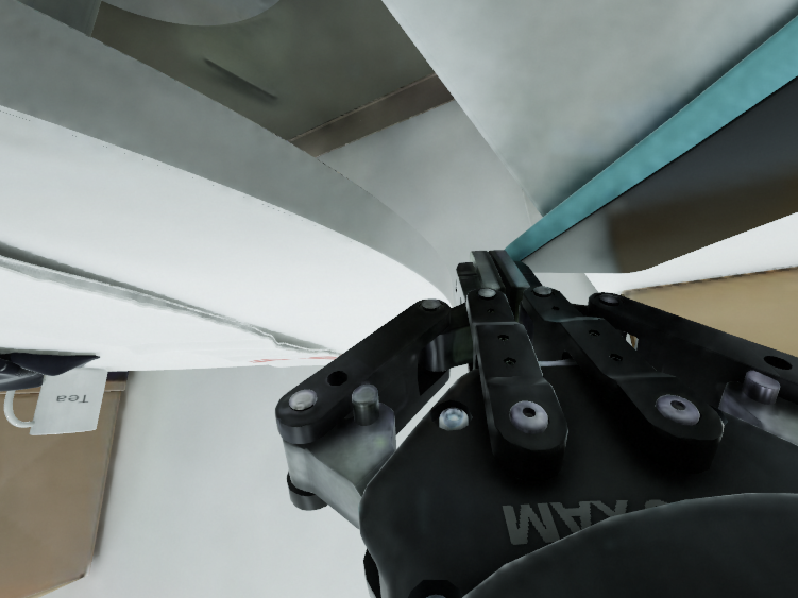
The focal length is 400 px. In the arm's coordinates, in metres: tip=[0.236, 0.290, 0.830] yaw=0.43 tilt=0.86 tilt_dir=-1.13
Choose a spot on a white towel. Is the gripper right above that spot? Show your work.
White towel: at (141, 324)
Going straight down, the gripper lands: above the picture
Gap right in the picture ~ -0.219 m
Gap up in the picture ~ -0.115 m
Picture right, in the arm's axes = (cos(yaw), sin(yaw)) = (cos(0.43), sin(0.43)) = (0.909, 0.417)
Picture up, in the arm's axes = (-sin(yaw), cos(yaw)) = (-0.417, 0.909)
Move = gap right * picture right + gap up * picture up = -0.219 * (0.909, 0.417) + (-0.115) * (-0.417, 0.909) = (-0.151, -0.196) m
Target = tip + move = (0.236, 0.290) + (-0.151, -0.196) = (0.085, 0.094) m
Length of the move = sqrt((-0.151)**2 + (-0.196)**2) = 0.247 m
Lined up (within 0.02 m)? 0.247 >= 0.02, so no
